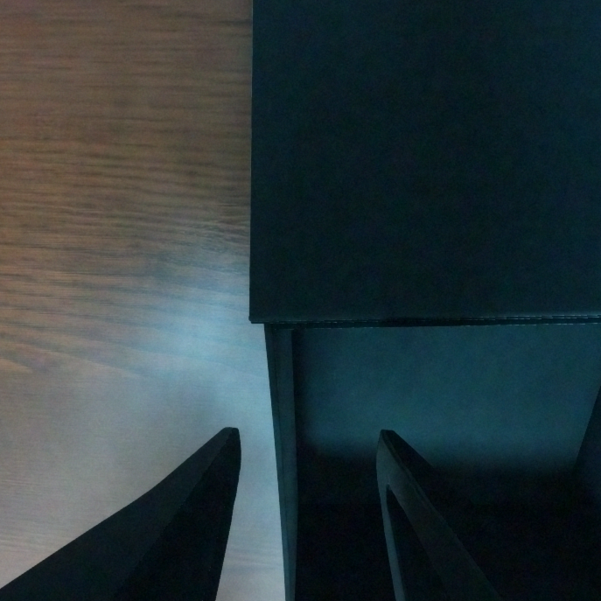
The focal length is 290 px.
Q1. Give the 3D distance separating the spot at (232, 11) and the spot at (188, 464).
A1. 7.2 inches.

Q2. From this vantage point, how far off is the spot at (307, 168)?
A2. 3.7 inches.

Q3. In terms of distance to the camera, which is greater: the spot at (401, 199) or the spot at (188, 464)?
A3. The spot at (401, 199).

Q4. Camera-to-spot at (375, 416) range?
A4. 7.6 inches.

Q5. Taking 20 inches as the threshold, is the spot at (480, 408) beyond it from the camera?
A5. No.

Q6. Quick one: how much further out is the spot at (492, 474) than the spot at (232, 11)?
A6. 2.8 inches.

